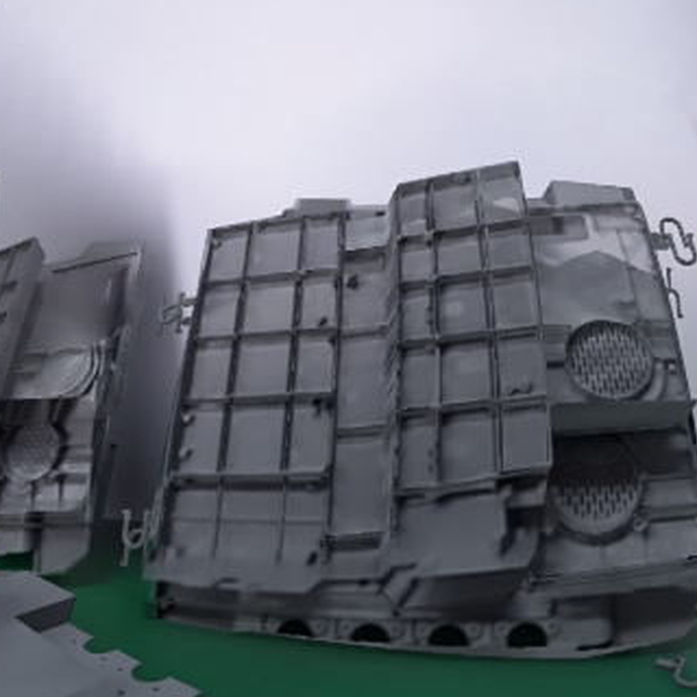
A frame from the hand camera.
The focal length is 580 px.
[request] How far into the scene is the leaning panel @ 558,188, counting from the camera? Use cm. Just the number.
[reply] 50.5
[request] How far into the scene is the spot at pixel 279,284, counting from the camera? Use cm. Just the number.
[reply] 49.8
[request] How far into the scene is the large grey molded panel @ 504,347, counting from the camera? Use cm. Just the number.
[reply] 39.3
[request] How far into the scene is the spot at pixel 105,419, counting from the camera? Use cm. Just the number.
[reply] 51.3
